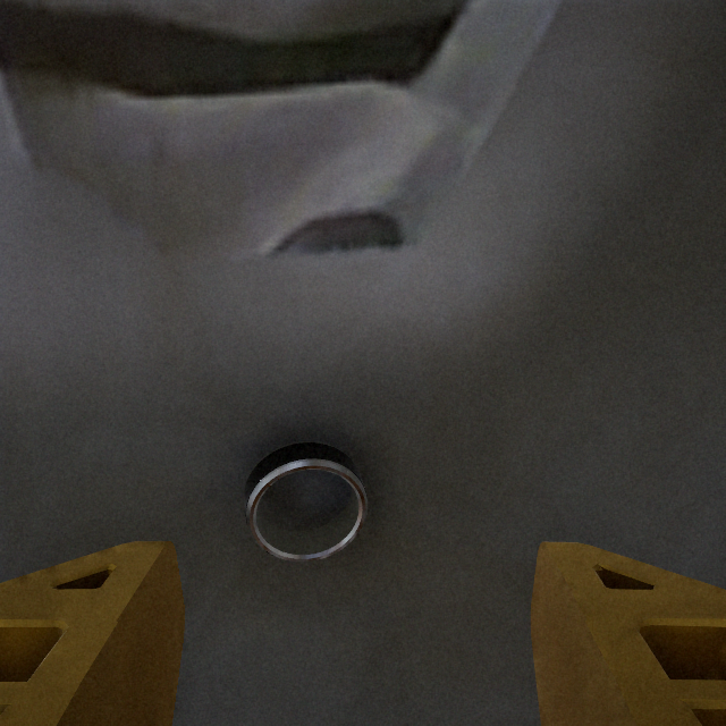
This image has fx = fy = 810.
(1) Estimate how far from the lens the black silver ring at (283, 545) is. (Unit: meters) Roughly is fine.
Solution: 0.14
(2) distance camera point (280, 459)
(Unit: meters) Roughly is fine.
Solution: 0.14
(3) Report the depth value at point (698, 608). (Unit: meters) Roughly is fine.
Solution: 0.07
